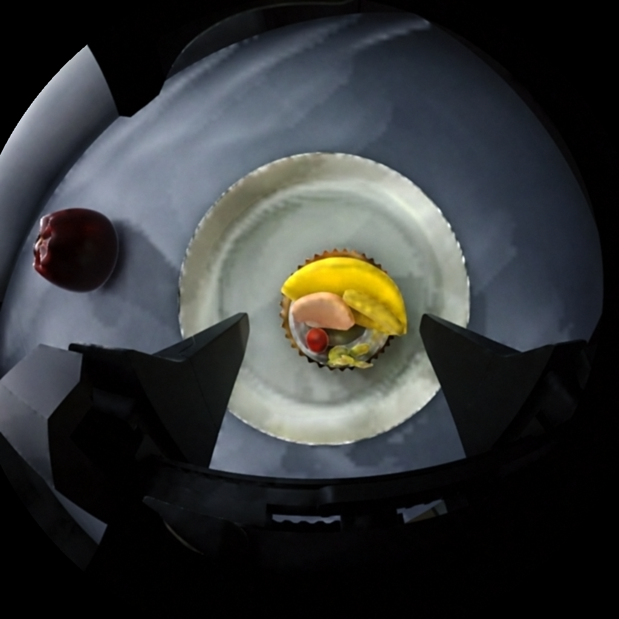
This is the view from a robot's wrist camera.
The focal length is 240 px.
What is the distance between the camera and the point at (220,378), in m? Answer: 0.082
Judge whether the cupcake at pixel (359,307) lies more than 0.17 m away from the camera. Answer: No.
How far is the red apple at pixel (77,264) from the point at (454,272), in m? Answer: 0.277
